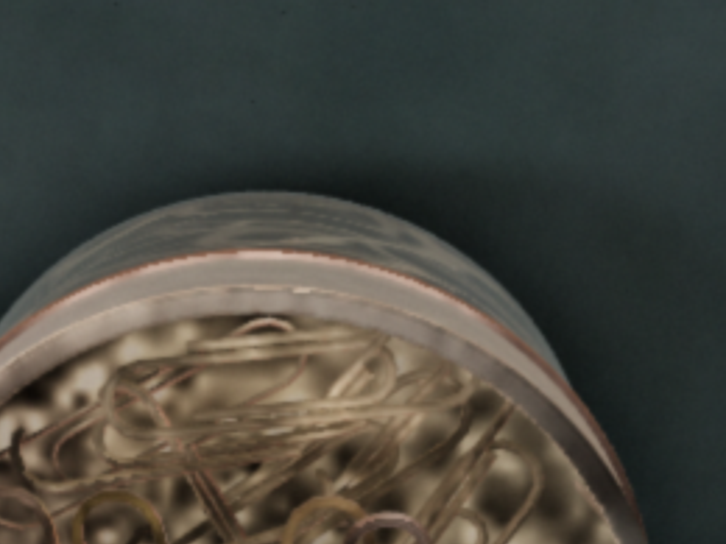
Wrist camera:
Is the spot at column 473, row 32 more than 30 cm from where the picture was taken? Reply YES or NO. NO.
From this vantage point, how far off is the round container at pixel column 476, row 327? Use cm. Tell me briefly. Roughly 13.7 cm.
quick q: the paper clip at pixel column 1, row 492 under 30 cm from the cam? Reply YES or NO. YES.
What's the camera's distance to the spot at column 124, row 405? Use cm. Tell me briefly. Roughly 14.1 cm.
quick q: the spot at column 325, row 417 farther from cam than the spot at column 93, row 191? Reply YES or NO. NO.
What is the true 3D distance from the paper clip at pixel column 1, row 492 to the round container at pixel column 476, row 327? Use cm. Tell me briefly. The distance is about 3.8 cm.
